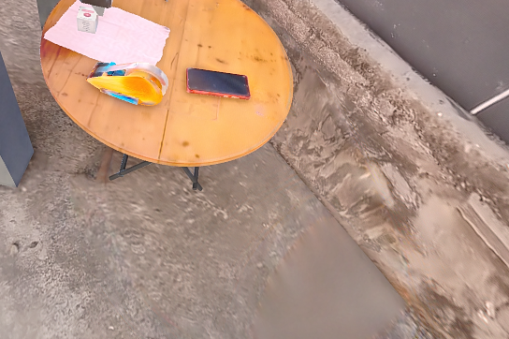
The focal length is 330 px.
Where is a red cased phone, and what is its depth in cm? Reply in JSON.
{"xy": [236, 81], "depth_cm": 88.1}
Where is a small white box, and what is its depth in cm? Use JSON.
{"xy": [88, 25], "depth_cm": 82.2}
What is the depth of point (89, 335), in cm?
96.2
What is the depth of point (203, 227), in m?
1.230
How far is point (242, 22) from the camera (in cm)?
104.8
